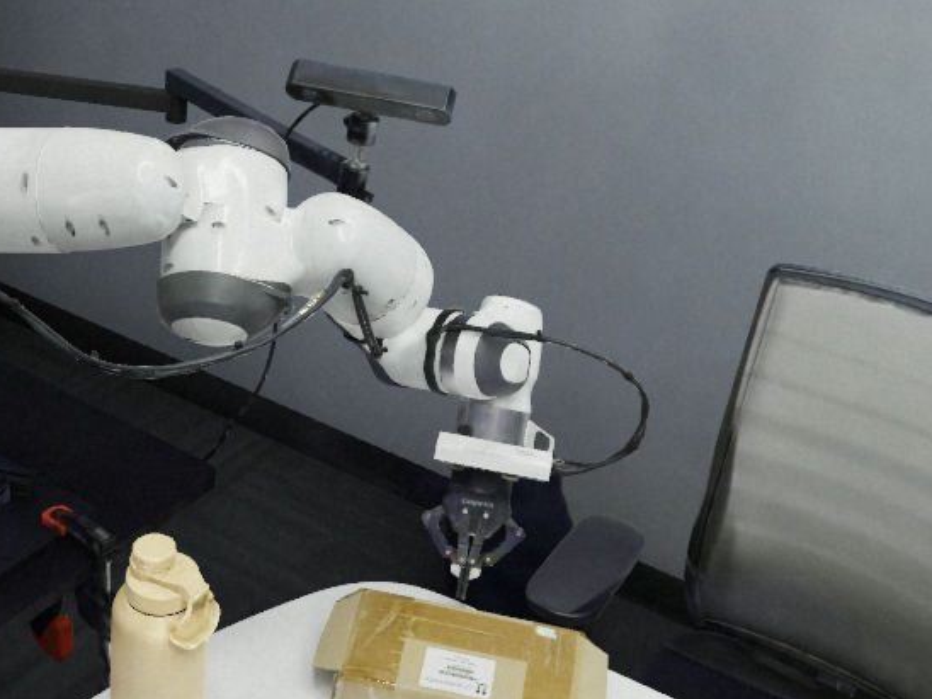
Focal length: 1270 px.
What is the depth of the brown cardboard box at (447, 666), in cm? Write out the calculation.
Physical span ≈ 31.6 cm
Opposite edges: (320, 641), (606, 698)
Span in pixels = √((606 − 320)² + (698 − 641)²) = 292 px
Depth = focal length × physical span ÷ span in pixels = 1270 × 31.6 ÷ 292 = 137.4 cm
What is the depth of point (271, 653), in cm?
141.9
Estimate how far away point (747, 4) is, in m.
2.181
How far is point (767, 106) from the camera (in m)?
2.221
